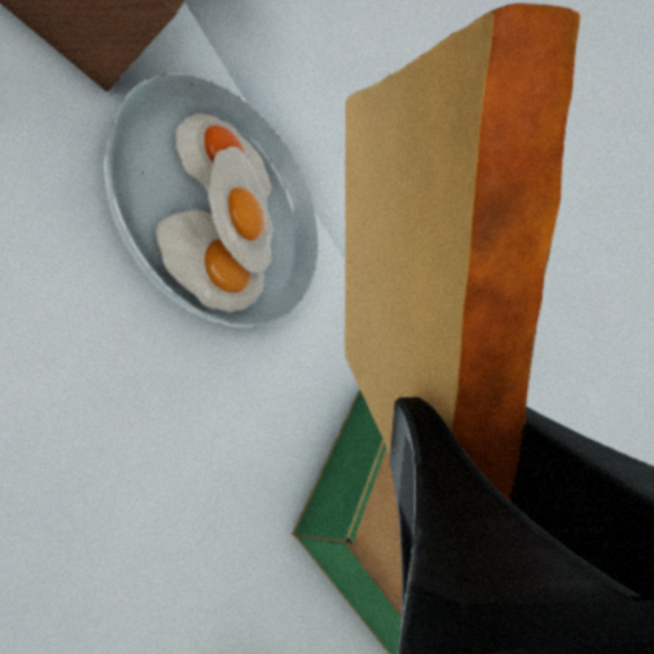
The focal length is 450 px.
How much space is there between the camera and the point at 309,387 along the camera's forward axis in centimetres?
35.9

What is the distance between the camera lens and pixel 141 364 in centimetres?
24.7

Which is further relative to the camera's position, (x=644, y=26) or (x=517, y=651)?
(x=644, y=26)

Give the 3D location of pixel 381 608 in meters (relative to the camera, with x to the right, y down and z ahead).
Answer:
(0.031, 0.184, 0.327)

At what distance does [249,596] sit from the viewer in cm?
28.1

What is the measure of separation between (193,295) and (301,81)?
0.197 m

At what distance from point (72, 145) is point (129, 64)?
0.058 meters

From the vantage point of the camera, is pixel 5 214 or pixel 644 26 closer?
pixel 5 214

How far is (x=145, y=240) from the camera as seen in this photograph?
0.842 feet

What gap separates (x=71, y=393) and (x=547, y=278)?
35.1 centimetres

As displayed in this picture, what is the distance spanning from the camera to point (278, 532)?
0.308 m

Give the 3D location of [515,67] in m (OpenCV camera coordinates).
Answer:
(0.029, -0.042, 0.070)

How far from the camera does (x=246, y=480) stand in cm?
29.4

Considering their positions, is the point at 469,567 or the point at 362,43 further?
the point at 362,43

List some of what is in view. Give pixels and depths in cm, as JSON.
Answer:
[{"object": "bread slice", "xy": [454, 243], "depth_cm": 8.9}, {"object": "fried egg", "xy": [197, 265], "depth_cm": 27.5}, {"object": "grey plate", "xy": [133, 144], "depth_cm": 26.0}]

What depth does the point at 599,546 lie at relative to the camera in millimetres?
83

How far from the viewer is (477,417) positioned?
0.315 feet

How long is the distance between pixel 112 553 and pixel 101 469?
0.129ft
